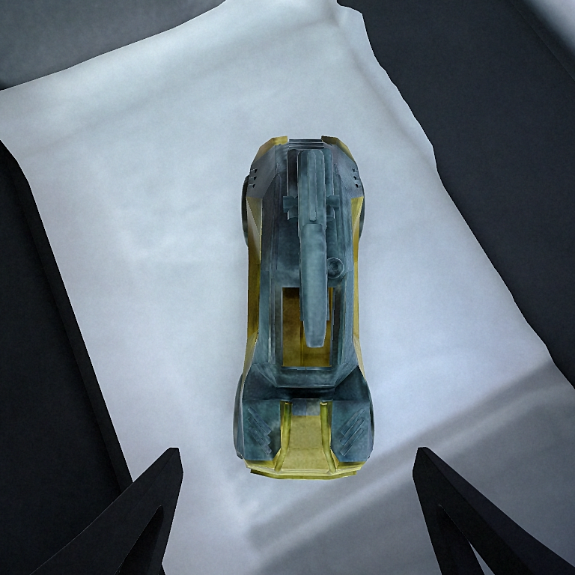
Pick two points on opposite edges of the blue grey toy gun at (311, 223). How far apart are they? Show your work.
Real size ≈ 5.7 cm
Opposite edges: (311, 149), (311, 347)
Size in pixels = 347 - 149 = 198 px
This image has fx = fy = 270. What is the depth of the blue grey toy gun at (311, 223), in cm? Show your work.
Depth = focal length * real size / size in pixels = 270 * 5.7 / 198 = 7.8 cm
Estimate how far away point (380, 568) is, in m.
0.145
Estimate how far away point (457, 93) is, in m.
0.149
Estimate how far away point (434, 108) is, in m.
0.166
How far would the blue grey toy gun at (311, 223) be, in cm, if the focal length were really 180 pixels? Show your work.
Depth = focal length * real size / size in pixels = 180 * 5.7 / 198 = 5.2 cm
